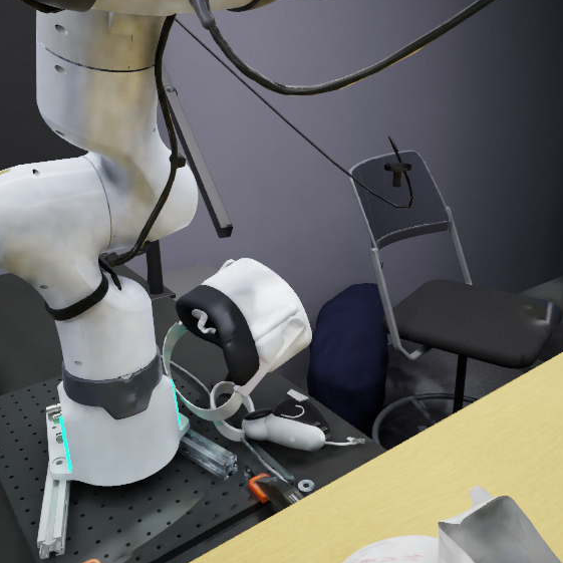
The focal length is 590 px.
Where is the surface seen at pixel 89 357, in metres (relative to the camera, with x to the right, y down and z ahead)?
(-0.219, 0.087, 0.675)

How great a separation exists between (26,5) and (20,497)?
56.95 inches

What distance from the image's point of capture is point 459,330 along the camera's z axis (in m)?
1.617

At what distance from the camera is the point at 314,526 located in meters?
0.624

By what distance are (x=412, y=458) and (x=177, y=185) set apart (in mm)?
432

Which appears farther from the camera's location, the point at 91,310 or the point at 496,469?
the point at 496,469

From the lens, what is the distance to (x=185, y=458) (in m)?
0.814

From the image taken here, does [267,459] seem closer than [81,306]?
No

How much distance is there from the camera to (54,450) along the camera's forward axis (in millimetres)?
776

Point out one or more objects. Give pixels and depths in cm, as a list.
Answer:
- headset (260, 305): 79.1 cm
- controller (282, 430): 82.1 cm
- chair (491, 339): 156.4 cm

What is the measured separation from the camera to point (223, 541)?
69.5cm

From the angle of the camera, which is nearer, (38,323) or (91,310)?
(91,310)

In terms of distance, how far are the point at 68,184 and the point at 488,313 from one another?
1.398m

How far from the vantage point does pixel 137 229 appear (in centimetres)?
65.2

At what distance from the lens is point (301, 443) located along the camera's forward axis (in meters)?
0.810

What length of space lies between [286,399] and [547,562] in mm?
580

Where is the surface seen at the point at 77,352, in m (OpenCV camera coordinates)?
(-0.233, 0.081, 0.677)

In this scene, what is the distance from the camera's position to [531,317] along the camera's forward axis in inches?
66.31
